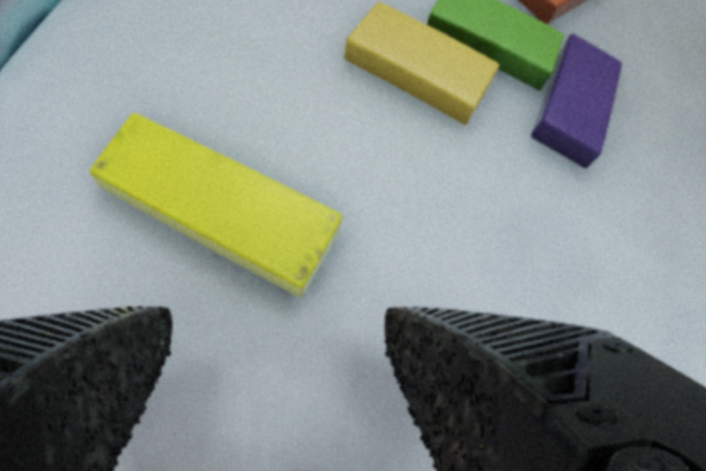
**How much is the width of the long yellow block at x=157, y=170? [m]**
0.032 meters

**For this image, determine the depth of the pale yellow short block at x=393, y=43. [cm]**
20.8 centimeters

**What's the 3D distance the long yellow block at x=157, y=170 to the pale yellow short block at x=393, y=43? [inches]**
4.3 inches

